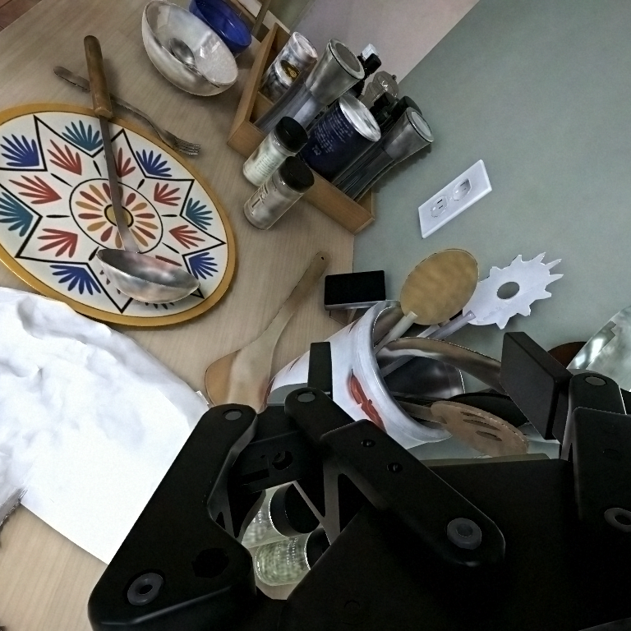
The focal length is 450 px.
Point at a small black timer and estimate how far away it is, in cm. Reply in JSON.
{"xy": [367, 284], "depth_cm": 65.2}
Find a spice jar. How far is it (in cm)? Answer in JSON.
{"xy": [278, 200], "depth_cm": 59.3}
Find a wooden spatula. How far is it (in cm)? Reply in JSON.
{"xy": [235, 372], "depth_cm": 49.5}
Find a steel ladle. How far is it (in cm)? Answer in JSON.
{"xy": [135, 278], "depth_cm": 38.9}
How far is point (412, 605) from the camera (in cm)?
6.6
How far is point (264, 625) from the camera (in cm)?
7.1
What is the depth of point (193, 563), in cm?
7.2
